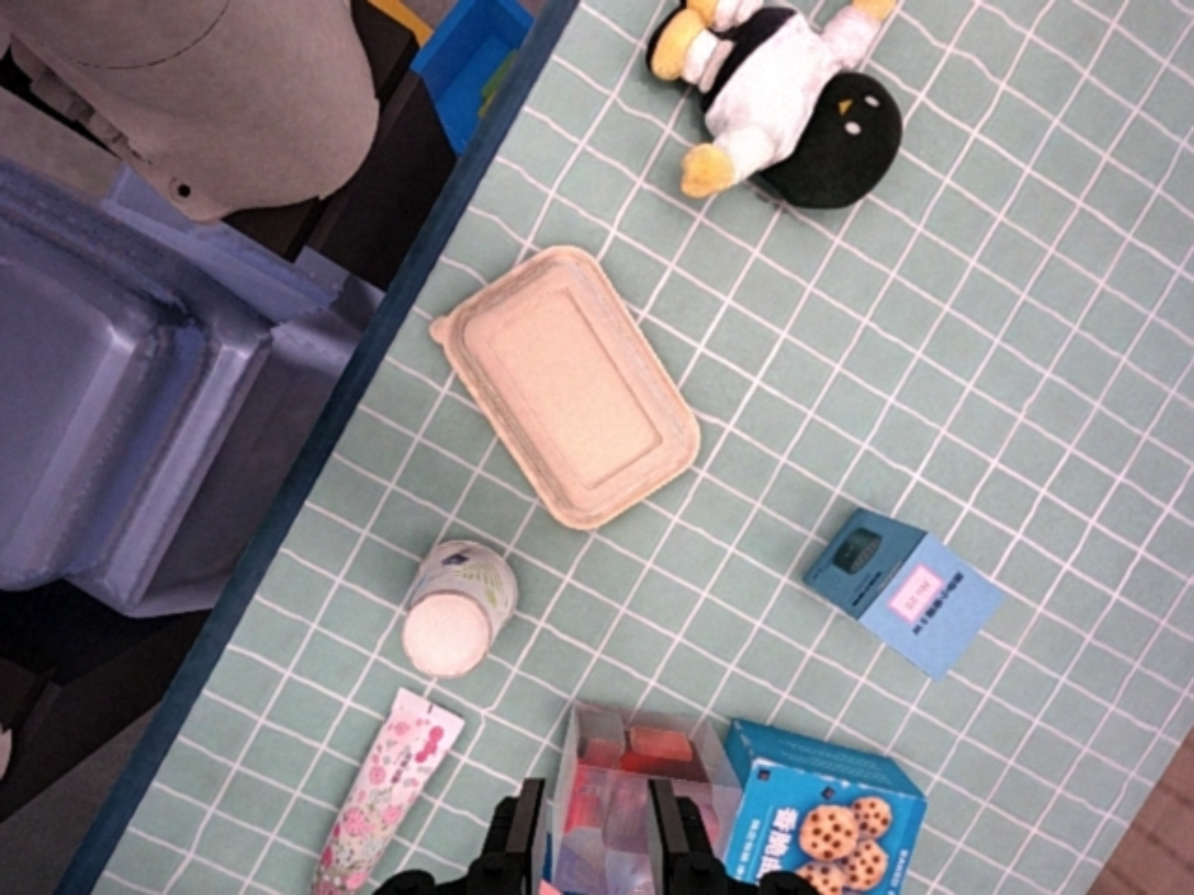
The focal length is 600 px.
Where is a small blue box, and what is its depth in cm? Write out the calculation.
Location: (875, 552)
Endpoints: (870, 631), (939, 540)
Apparent size = sqrt((939 - 870)**2 + (631 - 540)**2) = 114 px
Physical size ~ 7.0 cm
Depth = focal length * physical size / apparent size = 600 * 7.0 / 114 = 36.8 cm
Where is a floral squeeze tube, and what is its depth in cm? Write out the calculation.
Location: (394, 767)
Endpoints: (350, 788), (404, 815)
Apparent size = sqrt((404 - 350)**2 + (815 - 788)**2) = 60 px
Physical size ~ 4.3 cm
Depth = focal length * physical size / apparent size = 600 * 4.3 / 60 = 43.0 cm
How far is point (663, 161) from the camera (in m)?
0.420
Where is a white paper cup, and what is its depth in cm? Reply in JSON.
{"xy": [441, 636], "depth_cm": 35.8}
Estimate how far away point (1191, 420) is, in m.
0.462
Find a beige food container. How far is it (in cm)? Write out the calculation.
Location: (599, 379)
Endpoints: (504, 283), (642, 490)
Apparent size = sqrt((642 - 504)**2 + (490 - 283)**2) = 249 px
Physical size ~ 16.5 cm
Depth = focal length * physical size / apparent size = 600 * 16.5 / 249 = 39.8 cm
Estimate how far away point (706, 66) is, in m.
0.380
